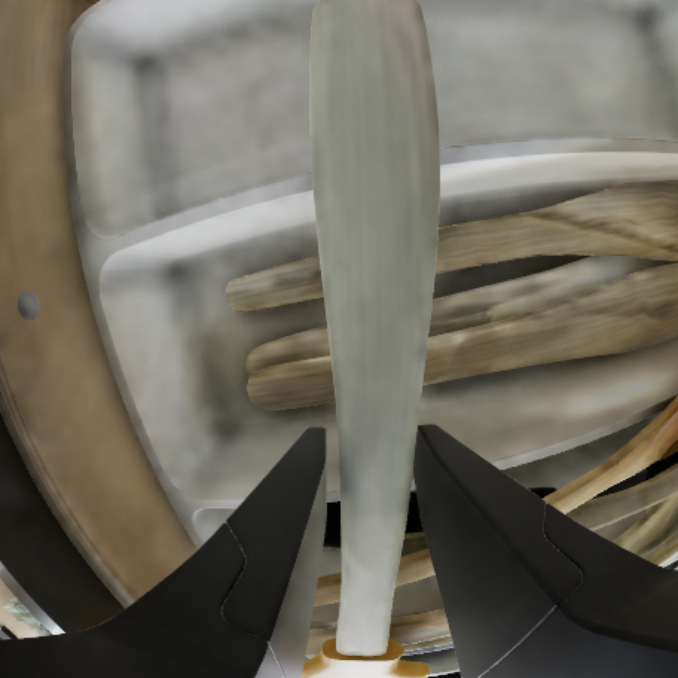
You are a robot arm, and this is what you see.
In the left-right direction, the wooden utensil at column 632, row 308 is displaced from the claw by 12.4 cm right.
The gripper's remaining advance to be level with the wooden utensil at column 632, row 308 is 4.8 cm.
In the gripper's frame, the wooden utensil at column 632, row 308 sits relative to its pointing line, up or down, at 1.9 cm up.
